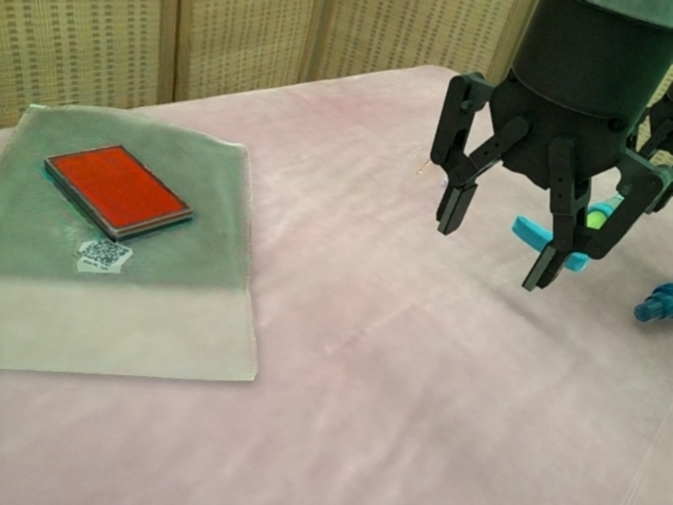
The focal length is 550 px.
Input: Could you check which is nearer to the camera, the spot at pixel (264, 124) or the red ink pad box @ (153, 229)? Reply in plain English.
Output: Measured from the camera, the closer of the spot at pixel (264, 124) and the red ink pad box @ (153, 229) is the red ink pad box @ (153, 229).
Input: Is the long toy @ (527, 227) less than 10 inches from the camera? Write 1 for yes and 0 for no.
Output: 0
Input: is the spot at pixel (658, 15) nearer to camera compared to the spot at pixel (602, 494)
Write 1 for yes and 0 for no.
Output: 1
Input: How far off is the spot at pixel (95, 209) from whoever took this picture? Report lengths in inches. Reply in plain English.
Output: By my estimate, the spot at pixel (95, 209) is 18.9 inches from the camera.
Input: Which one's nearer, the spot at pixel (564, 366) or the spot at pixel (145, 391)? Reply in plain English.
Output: Of the spot at pixel (564, 366) and the spot at pixel (145, 391), the lower depth value goes to the spot at pixel (145, 391).
